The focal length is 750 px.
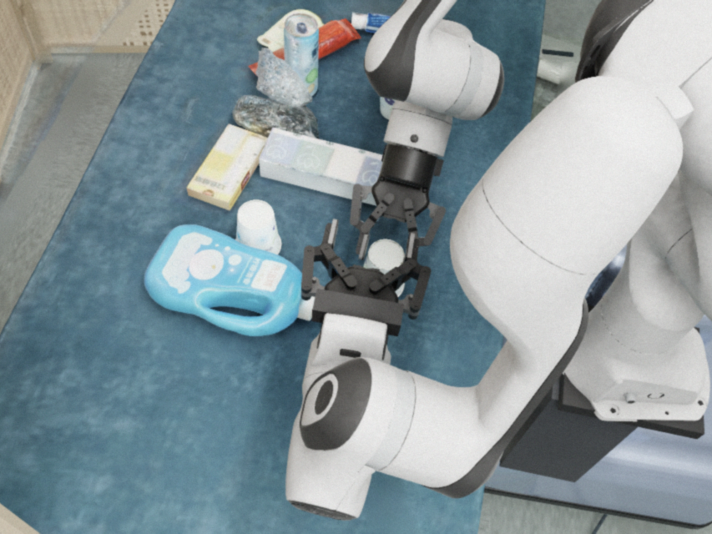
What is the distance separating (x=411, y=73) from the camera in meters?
0.90

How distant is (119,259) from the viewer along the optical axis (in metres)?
1.15

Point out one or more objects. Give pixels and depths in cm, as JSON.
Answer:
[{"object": "yellow small box", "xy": [206, 183], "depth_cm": 120.8}, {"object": "blue detergent bottle", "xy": [196, 260], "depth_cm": 108.2}, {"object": "long tissue box", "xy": [315, 170], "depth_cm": 120.6}, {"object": "red shiny package", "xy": [336, 29], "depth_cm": 138.1}, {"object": "dark plastic bag", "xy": [293, 119], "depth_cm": 125.8}]

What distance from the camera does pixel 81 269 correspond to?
3.730 ft

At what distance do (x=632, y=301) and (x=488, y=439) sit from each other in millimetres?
330

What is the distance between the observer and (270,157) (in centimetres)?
121.3

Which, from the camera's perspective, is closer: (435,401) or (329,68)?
(435,401)

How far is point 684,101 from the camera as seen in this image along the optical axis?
487 mm

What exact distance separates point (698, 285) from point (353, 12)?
945 mm

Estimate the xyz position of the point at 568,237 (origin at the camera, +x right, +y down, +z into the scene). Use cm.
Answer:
(14.0, -1.9, 49.0)

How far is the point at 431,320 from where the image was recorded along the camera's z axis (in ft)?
3.71

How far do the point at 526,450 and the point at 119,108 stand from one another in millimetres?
908

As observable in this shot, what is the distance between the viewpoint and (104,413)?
1.02 meters

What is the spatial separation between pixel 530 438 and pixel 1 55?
1.76 meters

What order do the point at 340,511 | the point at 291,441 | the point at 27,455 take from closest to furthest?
the point at 340,511, the point at 291,441, the point at 27,455

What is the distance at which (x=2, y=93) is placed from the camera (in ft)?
6.97

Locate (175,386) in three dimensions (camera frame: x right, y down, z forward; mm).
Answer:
(-249, 166, 1050)

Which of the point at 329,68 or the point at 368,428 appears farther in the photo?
the point at 329,68
